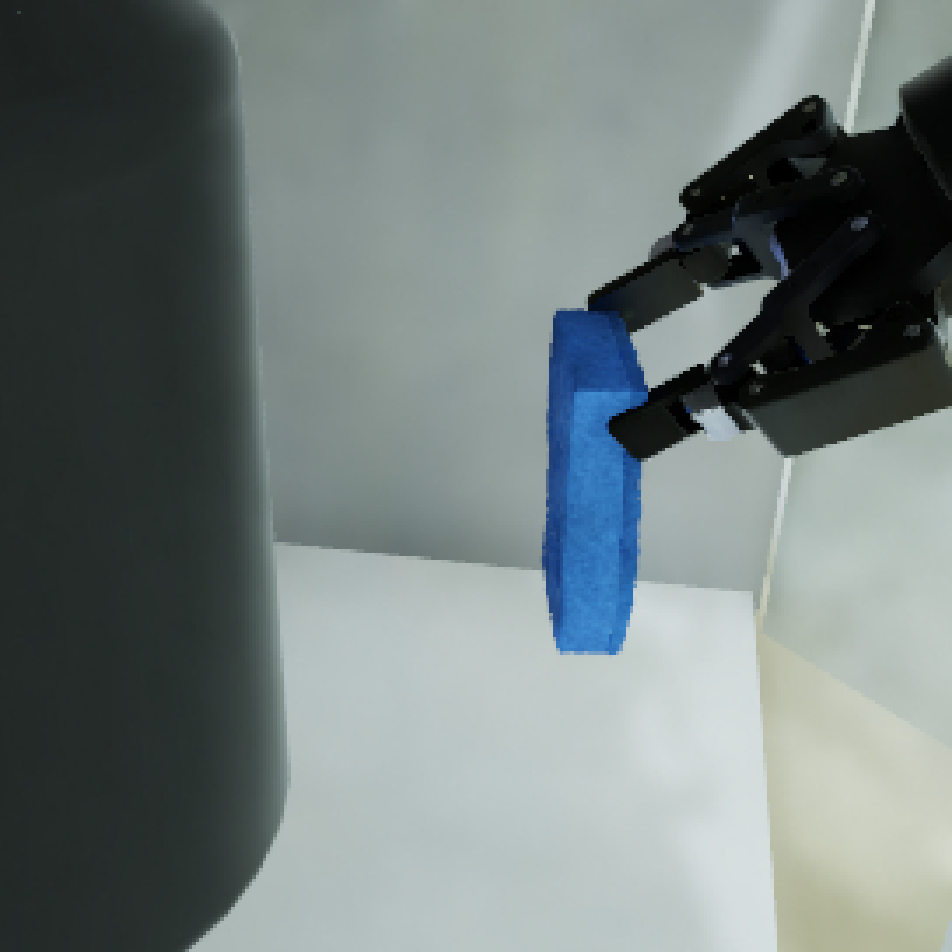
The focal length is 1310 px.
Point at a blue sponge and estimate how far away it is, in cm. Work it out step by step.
Location: (607, 586)
Endpoints: (585, 653), (600, 315)
Span in pixels = √((600 - 585)² + (653 - 315)²) = 338 px
Actual span ≈ 12.4 cm
Depth = focal length · actual span / span in pixels = 1310 · 12.4 / 338 = 48.1 cm
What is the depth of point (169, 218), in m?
0.251
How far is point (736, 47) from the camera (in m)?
0.624
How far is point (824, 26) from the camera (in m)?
0.610
